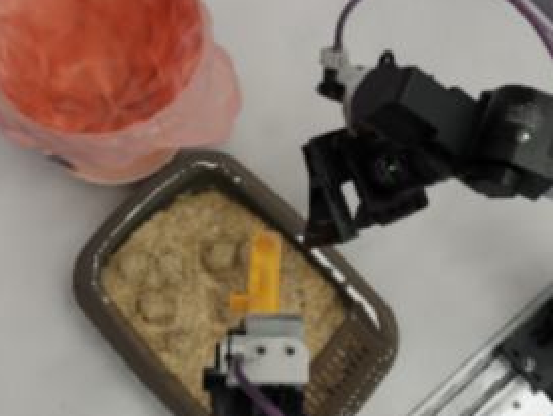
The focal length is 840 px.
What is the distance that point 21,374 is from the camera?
40.14 inches

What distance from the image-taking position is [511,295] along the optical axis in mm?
1102

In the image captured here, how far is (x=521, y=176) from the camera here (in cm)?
66.9

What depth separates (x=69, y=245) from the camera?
1061mm

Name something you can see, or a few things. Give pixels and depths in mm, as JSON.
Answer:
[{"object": "yellow litter scoop", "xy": [265, 273], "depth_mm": 886}]

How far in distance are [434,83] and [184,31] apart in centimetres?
34.1

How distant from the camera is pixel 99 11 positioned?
1.02m

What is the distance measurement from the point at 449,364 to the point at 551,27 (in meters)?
0.52

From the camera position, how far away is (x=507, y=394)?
1.08 meters

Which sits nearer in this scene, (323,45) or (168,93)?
(168,93)

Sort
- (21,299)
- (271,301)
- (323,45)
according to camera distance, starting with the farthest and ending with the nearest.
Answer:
1. (323,45)
2. (21,299)
3. (271,301)

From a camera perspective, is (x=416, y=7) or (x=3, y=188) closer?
(x=3, y=188)

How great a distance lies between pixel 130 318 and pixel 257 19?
44.5cm

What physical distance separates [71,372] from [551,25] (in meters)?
0.83

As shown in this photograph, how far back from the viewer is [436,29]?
118.1 cm

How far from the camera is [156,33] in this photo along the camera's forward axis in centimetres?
103.5

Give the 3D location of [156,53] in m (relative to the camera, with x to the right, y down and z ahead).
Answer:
(-0.150, -0.193, 1.040)

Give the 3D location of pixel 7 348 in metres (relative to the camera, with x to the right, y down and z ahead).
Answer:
(-0.330, 0.172, 1.025)
